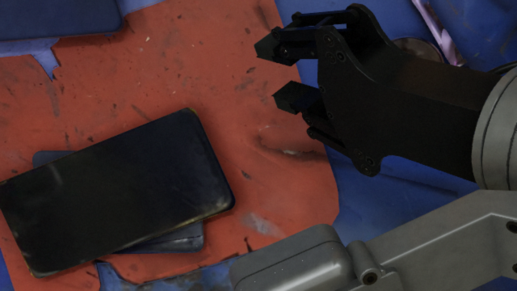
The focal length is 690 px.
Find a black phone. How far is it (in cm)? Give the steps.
Pixel: (136, 197)
Endpoints: (13, 236), (216, 155)
Size in pixels = √((216 − 13)² + (236 − 155)²) = 219 px
Physical size ≈ 16.1 cm
Depth = focal length × physical size ÷ size in pixels = 690 × 16.1 ÷ 219 = 50.7 cm
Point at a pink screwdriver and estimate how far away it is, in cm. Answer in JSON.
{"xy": [430, 18], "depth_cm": 49.0}
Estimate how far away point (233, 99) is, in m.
0.51
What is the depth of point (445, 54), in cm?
49.2
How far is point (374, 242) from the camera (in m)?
0.24
